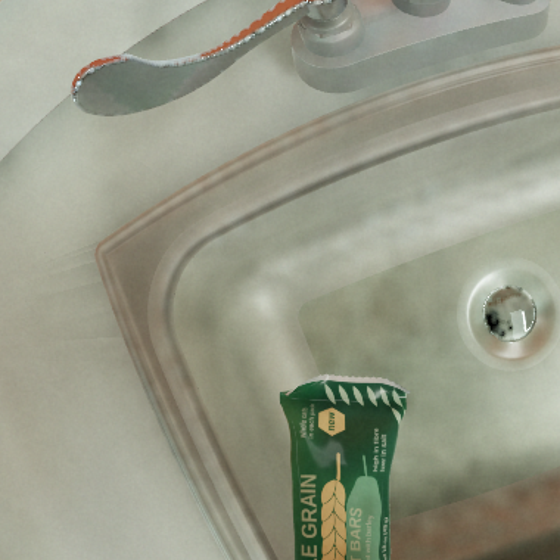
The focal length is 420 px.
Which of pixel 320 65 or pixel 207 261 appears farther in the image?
pixel 207 261

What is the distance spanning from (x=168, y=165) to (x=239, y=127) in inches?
1.87

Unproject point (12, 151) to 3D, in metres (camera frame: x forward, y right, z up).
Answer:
(0.291, -0.213, 0.117)

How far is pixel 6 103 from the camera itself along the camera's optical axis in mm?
243

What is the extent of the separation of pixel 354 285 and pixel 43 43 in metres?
0.281

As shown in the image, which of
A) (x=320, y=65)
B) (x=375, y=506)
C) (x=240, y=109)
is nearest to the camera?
(x=375, y=506)

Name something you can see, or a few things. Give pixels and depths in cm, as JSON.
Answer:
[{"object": "green snack bar", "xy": [329, 495], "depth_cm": 14.2}]

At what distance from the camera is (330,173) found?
0.706 ft

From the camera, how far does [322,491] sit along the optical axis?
0.143 meters

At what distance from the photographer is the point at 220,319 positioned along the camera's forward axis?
31.0 cm

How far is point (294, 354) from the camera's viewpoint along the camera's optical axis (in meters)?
0.333

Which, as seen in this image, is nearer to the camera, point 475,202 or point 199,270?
point 199,270

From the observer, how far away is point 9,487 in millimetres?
294

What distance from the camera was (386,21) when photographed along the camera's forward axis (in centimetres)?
18.9

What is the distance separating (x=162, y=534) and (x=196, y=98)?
0.932 ft

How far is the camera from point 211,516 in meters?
0.229

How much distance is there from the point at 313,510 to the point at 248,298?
20.7cm

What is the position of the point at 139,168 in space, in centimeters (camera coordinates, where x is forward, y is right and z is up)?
(25.2, -8.7, 7.3)
